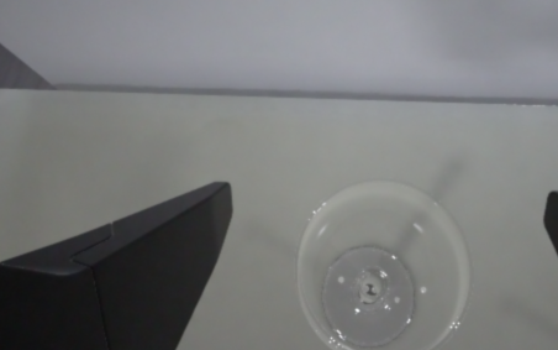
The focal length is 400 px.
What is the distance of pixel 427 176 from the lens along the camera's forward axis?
0.259 meters

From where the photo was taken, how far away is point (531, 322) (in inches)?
8.66

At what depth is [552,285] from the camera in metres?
0.223

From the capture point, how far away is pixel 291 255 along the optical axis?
10.19 inches

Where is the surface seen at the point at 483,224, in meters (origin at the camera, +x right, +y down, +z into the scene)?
(0.132, 0.032, 0.242)

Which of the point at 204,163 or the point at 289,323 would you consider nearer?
the point at 289,323

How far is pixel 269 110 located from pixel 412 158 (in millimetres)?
110

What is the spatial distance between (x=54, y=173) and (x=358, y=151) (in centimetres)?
21.1

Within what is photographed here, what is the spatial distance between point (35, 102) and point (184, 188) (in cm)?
14.4

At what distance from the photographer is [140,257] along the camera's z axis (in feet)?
0.252

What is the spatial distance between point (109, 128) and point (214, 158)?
0.085 m

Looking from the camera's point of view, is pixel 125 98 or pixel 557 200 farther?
pixel 125 98

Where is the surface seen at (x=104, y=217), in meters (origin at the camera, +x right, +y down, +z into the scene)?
(-0.111, 0.025, 0.290)

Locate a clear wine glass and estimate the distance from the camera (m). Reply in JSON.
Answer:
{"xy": [368, 256], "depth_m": 0.179}

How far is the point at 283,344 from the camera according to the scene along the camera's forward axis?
243 mm

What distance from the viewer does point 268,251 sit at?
0.861ft

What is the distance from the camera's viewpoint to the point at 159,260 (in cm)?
8.3

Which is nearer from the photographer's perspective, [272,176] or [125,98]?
[272,176]
